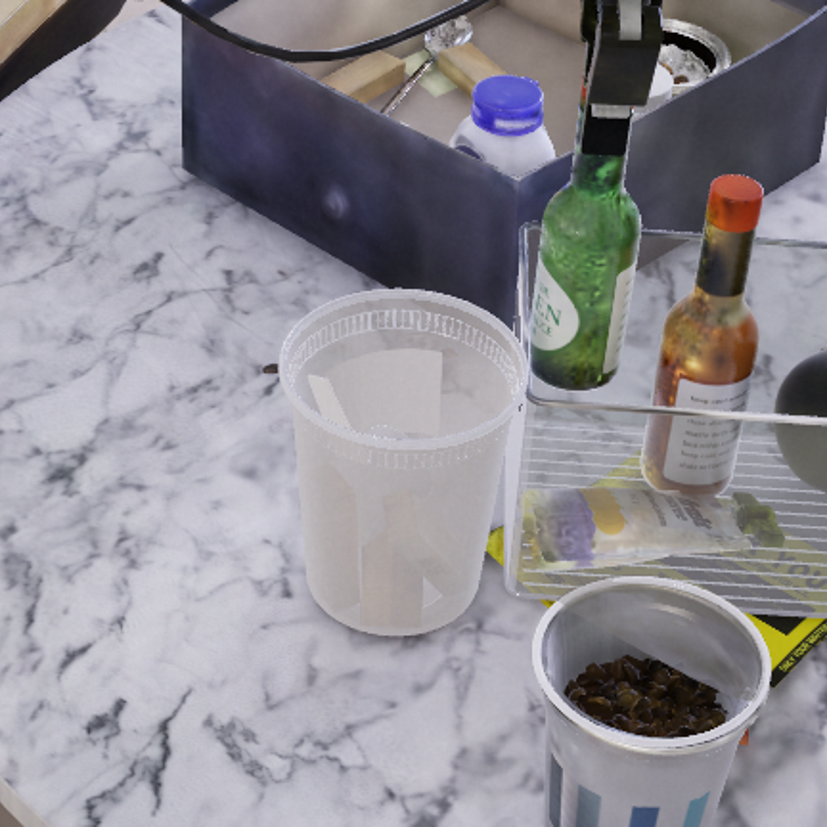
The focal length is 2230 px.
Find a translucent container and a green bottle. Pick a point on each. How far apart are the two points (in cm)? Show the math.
Translucent container: pixel (406, 347), depth ≈ 109.4 cm
Green bottle: pixel (569, 360), depth ≈ 112.6 cm
Difference across the image ≈ 8.3 cm
Depth difference = 112.6 - 109.4 = 3.2 cm
Straight-line distance = √(difference across the image² + depth difference²) = √(8.3² + 3.2²) = 8.9 cm
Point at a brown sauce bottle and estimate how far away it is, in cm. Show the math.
Pixel: (695, 370)
Edge pixels: (670, 309), (757, 324)
Size in the image = √((757 - 670)² + (324 - 309)²) = 88 px
Real size ≈ 4.4 cm
Distance from the camera = focal length × real size / size in the image = 2230 × 4.4 / 88 = 111.5 cm
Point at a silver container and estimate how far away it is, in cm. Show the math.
Pixel: (655, 780)
Edge pixels: (545, 758), (733, 756)
Size in the image = √((733 - 545)² + (758 - 756)²) = 188 px
Real size ≈ 7.9 cm
Distance from the camera = focal length × real size / size in the image = 2230 × 7.9 / 188 = 93.7 cm
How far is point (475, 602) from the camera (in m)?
1.111
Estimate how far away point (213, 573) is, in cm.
111.9
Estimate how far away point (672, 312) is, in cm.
111.9
